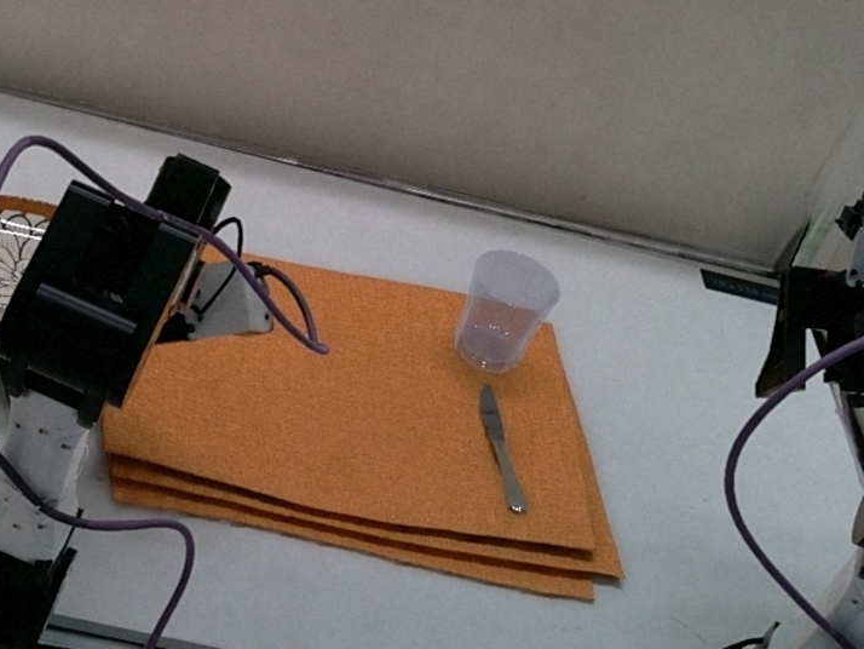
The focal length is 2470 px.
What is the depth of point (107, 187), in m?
1.68
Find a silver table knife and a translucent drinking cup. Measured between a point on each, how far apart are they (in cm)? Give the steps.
Silver table knife: pixel (513, 494), depth ≈ 215.3 cm
Translucent drinking cup: pixel (497, 291), depth ≈ 234.0 cm
Difference in the image plane ≈ 16.9 cm
Depth difference = 234.0 - 215.3 = 18.7 cm
Straight-line distance = √(difference in the image plane² + depth difference²) = √(16.9² + 18.7²) = 25.2 cm
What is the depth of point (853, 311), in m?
2.01
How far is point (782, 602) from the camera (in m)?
2.18
